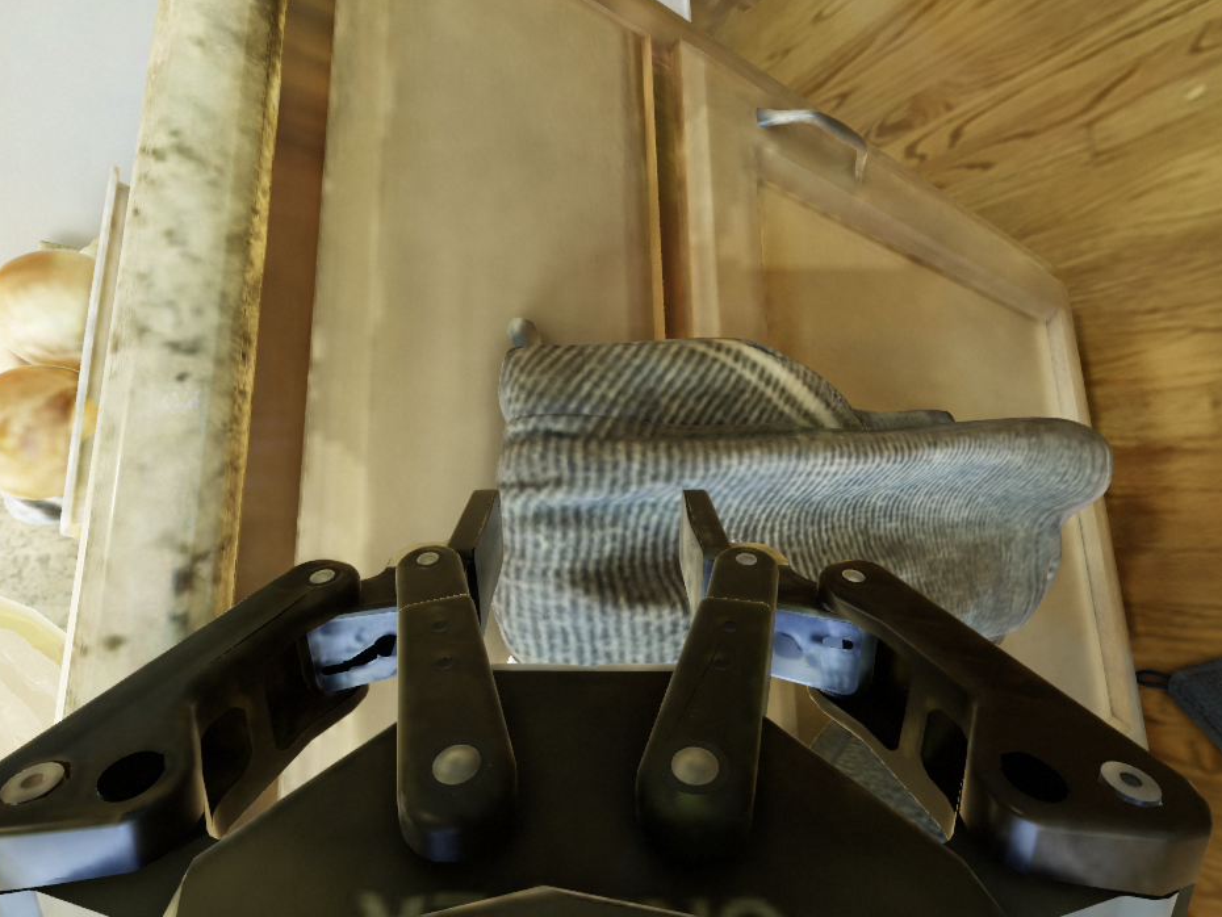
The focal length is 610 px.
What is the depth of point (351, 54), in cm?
21.3
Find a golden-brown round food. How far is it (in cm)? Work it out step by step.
Position in the image: (20, 449)
Opposite edges: (9, 495), (21, 366)
Size in pixels = √((21 − 9)² + (495 − 366)²) = 130 px
Actual size ≈ 9.1 cm
Depth = focal length × actual size ÷ size in pixels = 610 × 9.1 ÷ 130 = 42.7 cm
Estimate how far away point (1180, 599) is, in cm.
65.5
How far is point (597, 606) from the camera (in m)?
0.182
